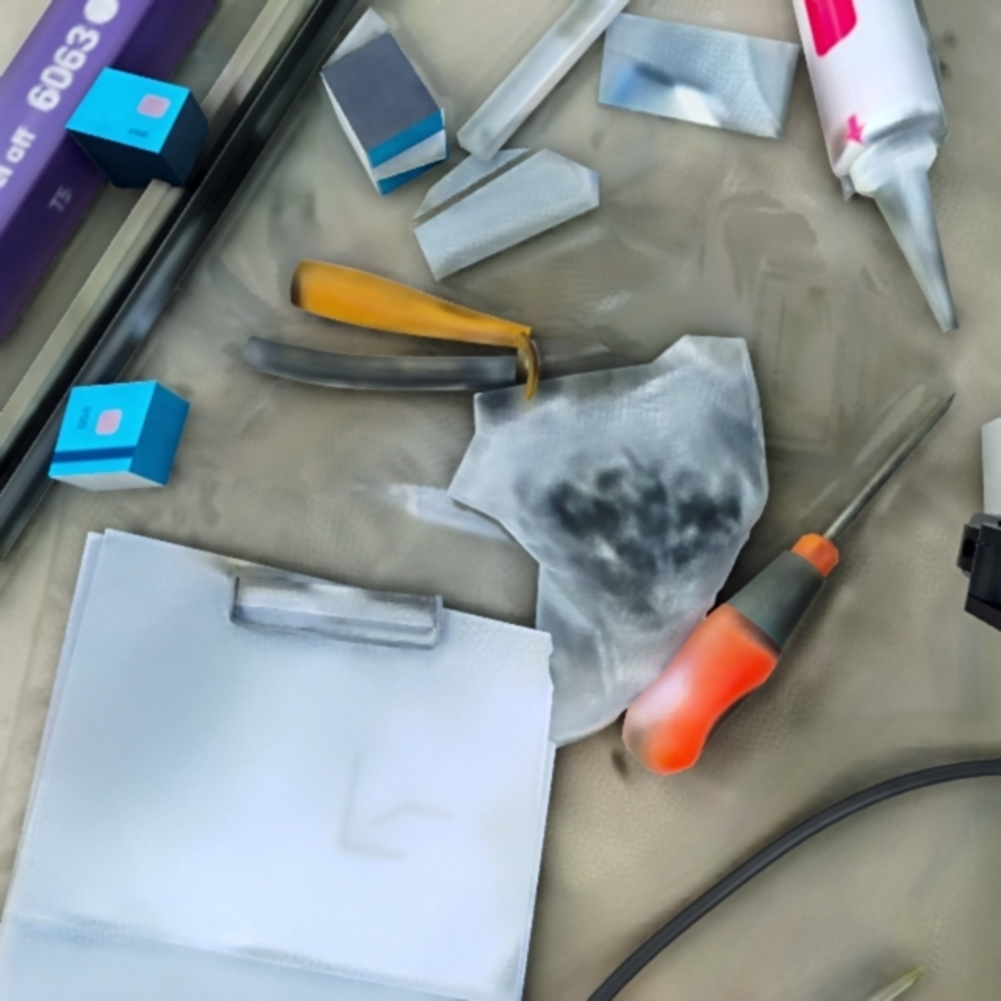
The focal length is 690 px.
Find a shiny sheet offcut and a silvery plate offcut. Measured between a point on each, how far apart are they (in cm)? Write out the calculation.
Shiny sheet offcut: at (678, 55), depth ~ 36.0 cm
Silvery plate offcut: at (551, 191), depth ~ 35.0 cm
Gap across the image ~ 10.0 cm
Depth gap = 36.0 - 35.0 = 1.0 cm
Distance = sqrt(gap across the image**2 + depth gap**2) = sqrt(10.0**2 + 1.0**2) = 10.0 cm
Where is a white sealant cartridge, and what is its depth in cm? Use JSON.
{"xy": [870, 72], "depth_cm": 30.6}
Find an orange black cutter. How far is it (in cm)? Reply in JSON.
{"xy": [349, 290], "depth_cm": 32.6}
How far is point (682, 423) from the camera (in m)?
0.30
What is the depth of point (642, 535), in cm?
29.5
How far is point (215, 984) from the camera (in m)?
0.28
